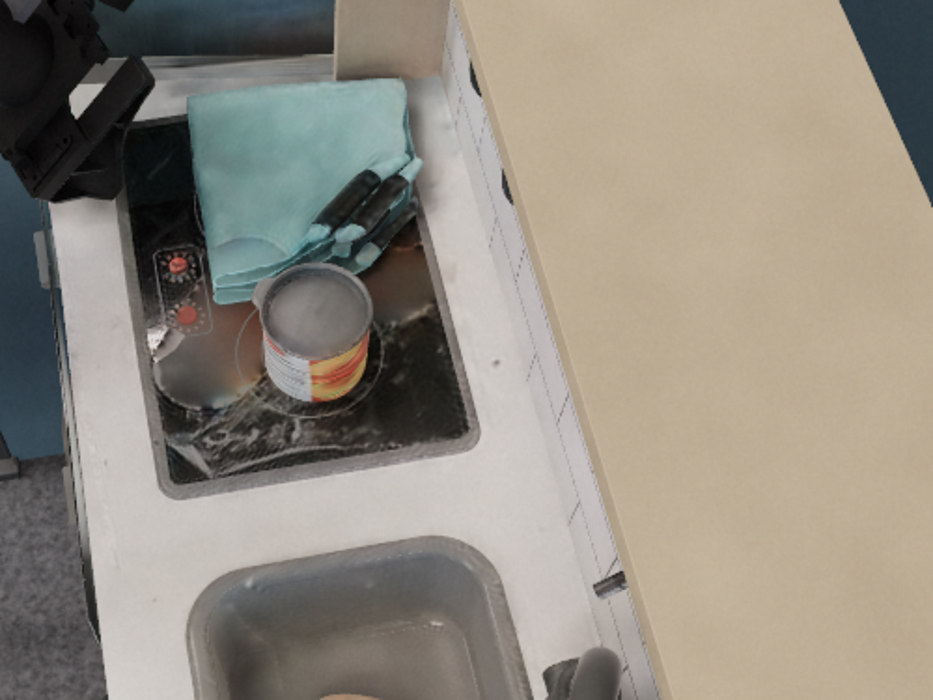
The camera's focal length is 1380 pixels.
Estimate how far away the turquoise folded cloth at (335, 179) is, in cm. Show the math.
Real size ≈ 14.5 cm
Edge pixels: (199, 201), (423, 165)
Size in the image = √((423 − 199)² + (201 − 165)²) = 227 px
Distance from the camera = focal length × real size ÷ size in the image = 1380 × 14.5 ÷ 227 = 88.1 cm
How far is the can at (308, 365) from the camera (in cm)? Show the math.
Real size ≈ 6.0 cm
Edge pixels: (264, 365), (365, 365)
Size in the image = 365 − 264 = 101 px
Distance from the camera = focal length × real size ÷ size in the image = 1380 × 6.0 ÷ 101 = 82.0 cm
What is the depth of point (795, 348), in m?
0.365
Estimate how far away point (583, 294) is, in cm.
37.0
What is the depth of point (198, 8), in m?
0.961
